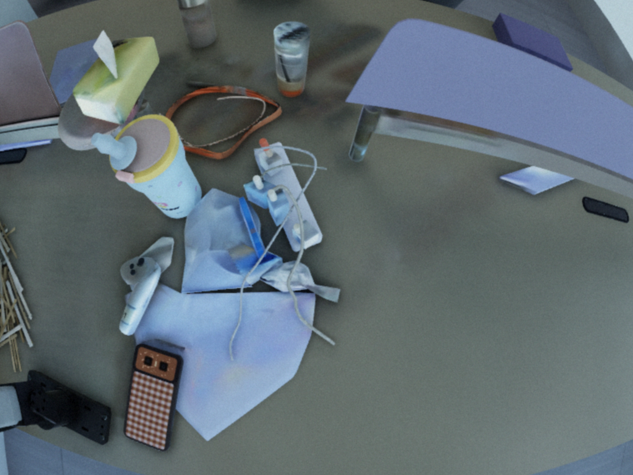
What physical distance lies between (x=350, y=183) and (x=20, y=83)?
0.633 meters

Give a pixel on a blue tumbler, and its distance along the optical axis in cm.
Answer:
[178, 199], 48.0 cm

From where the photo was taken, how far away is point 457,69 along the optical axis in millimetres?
371

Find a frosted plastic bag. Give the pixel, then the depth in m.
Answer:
[207,226], 0.509 m

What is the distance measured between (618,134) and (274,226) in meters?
0.625

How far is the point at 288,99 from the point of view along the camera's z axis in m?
0.628

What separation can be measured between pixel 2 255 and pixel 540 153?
107.2 centimetres

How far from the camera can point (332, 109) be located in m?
0.626

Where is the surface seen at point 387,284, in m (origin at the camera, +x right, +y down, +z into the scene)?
(0.115, 0.076, 0.532)

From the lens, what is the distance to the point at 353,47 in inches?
27.07

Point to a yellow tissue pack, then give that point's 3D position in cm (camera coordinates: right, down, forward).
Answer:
[119,93], at (-26.6, -19.9, 37.2)

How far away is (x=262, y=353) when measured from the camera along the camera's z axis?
1.594 feet

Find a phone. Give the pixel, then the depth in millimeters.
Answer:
(151, 430), 425 millimeters

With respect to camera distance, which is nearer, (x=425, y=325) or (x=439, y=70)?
(x=439, y=70)

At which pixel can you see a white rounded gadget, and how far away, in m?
(141,267), 0.477 m

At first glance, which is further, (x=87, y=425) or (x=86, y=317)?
(x=86, y=317)

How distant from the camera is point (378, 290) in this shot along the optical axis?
1.731ft

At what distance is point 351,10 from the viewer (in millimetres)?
735

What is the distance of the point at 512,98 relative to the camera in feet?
1.289

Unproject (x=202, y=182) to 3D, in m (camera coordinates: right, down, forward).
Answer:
(-0.202, -0.099, 0.565)

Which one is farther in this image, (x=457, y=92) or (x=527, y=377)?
(x=527, y=377)

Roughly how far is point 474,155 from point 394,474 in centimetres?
61.7
